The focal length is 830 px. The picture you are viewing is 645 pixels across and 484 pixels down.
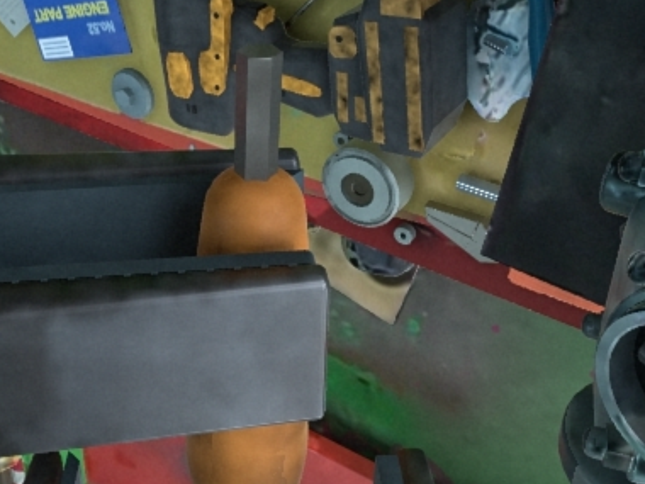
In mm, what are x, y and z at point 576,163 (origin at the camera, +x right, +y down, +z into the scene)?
(136, -43, 463)

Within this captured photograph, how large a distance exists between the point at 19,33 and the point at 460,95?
0.522 metres

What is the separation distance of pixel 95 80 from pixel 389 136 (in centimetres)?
39.0

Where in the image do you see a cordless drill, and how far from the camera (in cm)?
(398, 94), 58.9 cm

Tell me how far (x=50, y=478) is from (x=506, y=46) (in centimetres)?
53.8

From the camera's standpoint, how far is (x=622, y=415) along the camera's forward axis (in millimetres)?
254

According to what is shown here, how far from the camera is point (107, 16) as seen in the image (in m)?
0.796

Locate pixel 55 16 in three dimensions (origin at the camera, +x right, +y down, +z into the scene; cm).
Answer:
(-27.7, -23.4, 83.0)

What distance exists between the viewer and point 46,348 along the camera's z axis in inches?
3.63

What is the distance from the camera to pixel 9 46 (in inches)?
35.56

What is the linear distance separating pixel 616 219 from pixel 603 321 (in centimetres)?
17.1

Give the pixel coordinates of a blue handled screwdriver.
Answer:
(538, 24)

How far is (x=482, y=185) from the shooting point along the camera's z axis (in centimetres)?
66.6

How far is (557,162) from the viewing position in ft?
1.536

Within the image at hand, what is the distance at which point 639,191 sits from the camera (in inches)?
11.15

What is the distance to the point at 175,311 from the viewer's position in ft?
0.305
